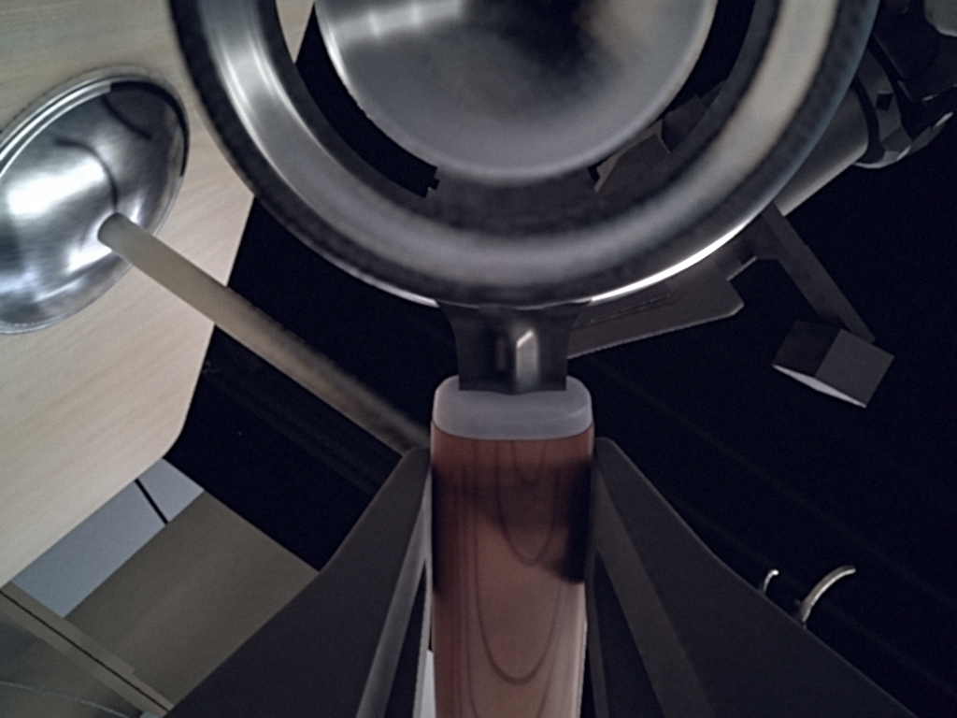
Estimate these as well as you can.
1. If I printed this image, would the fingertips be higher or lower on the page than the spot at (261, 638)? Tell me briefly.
The fingertips are higher in the image.
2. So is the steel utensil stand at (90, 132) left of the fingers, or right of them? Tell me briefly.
My answer: left.
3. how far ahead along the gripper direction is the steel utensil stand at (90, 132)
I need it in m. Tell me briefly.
It's 0.261 metres.
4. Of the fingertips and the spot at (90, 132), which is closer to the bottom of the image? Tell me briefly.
The fingertips are nearer the bottom of the image than the spot at (90, 132).
